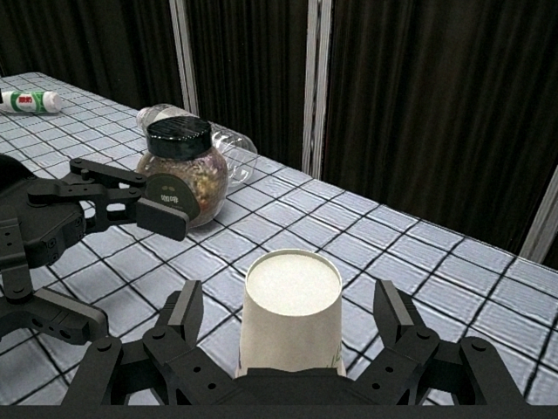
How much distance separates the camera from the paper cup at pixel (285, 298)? I'd say 205 millimeters.
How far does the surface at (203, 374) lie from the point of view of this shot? The surface at (203, 374) sits about 123 millimeters away.
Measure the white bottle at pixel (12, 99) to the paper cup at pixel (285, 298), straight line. Roughly 717 millimeters.
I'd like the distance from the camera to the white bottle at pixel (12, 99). Estimated at 688 millimeters.
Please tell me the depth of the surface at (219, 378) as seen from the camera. Approximately 122 millimeters.
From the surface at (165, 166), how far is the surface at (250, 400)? It comes to 289 millimeters.
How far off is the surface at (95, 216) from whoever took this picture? 281 millimeters, roughly.
